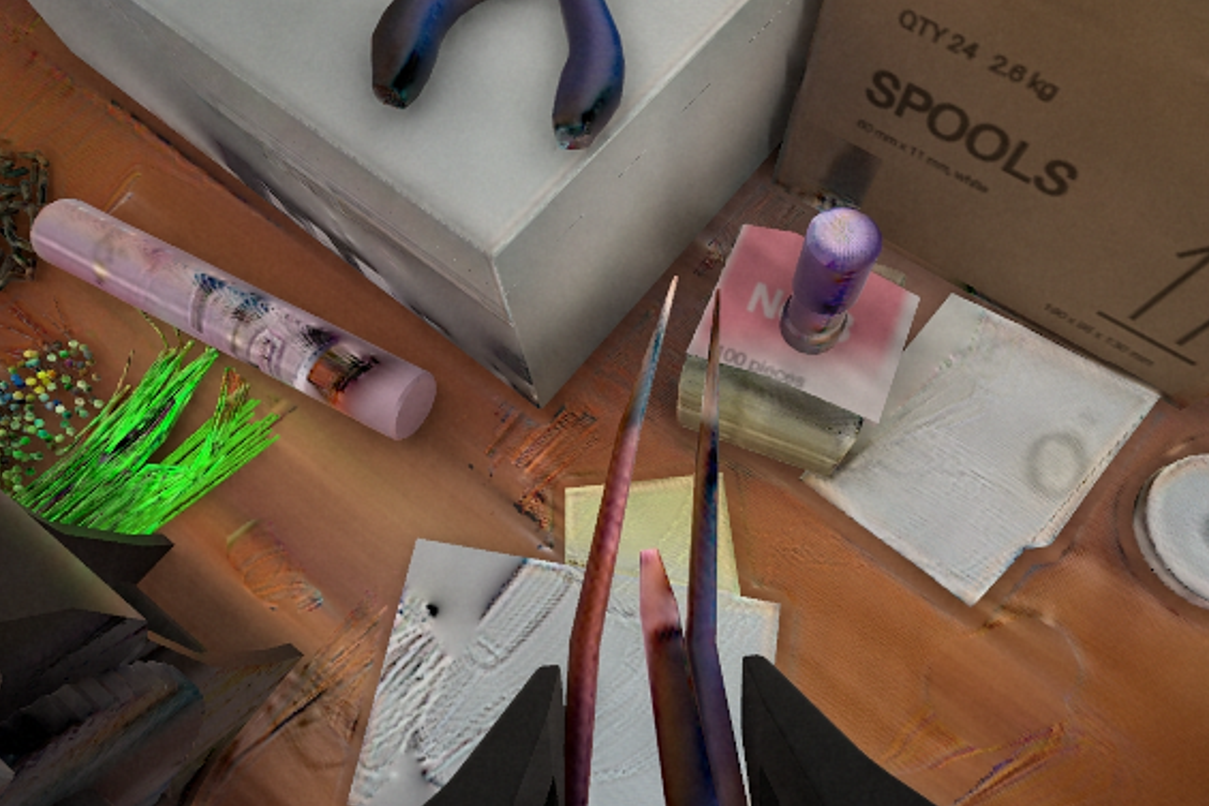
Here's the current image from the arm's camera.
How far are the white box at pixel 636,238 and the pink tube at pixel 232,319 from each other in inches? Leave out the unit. 6.1
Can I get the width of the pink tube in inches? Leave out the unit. 1.1
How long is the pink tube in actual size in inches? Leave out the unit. 6.9
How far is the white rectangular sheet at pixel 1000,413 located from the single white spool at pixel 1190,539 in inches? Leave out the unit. 3.0
